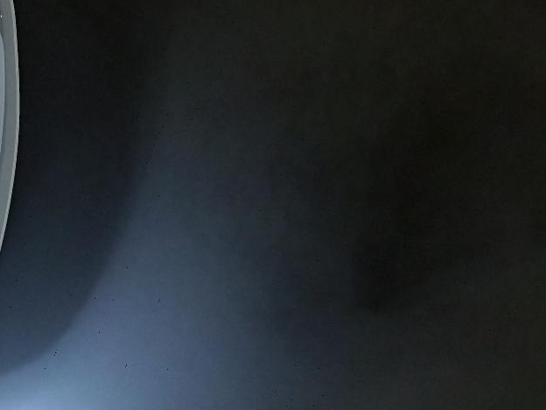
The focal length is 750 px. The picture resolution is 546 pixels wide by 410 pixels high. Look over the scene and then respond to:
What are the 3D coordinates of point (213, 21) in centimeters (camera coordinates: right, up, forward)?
(-1.7, 5.3, 22.2)

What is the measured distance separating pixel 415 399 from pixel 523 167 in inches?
3.00

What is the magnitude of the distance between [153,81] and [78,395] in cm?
9.9

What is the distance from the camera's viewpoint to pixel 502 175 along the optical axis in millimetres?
213

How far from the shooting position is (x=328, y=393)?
22.4 cm

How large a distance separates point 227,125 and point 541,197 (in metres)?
0.09

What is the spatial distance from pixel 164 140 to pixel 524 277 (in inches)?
4.49

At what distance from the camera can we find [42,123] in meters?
0.23

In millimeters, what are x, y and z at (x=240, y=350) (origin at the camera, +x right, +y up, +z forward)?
(-10, -44, 227)

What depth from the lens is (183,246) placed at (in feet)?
0.75

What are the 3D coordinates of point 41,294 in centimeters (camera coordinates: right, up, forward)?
(-7.0, -2.8, 23.4)

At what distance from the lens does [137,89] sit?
0.23 metres

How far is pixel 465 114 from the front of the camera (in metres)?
0.21

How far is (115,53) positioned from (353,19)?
7.1 cm

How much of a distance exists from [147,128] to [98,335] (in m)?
0.07

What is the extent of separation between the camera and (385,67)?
0.709ft

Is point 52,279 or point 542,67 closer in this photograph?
point 542,67

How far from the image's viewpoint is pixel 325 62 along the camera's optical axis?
218 mm

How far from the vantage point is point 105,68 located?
22.7cm
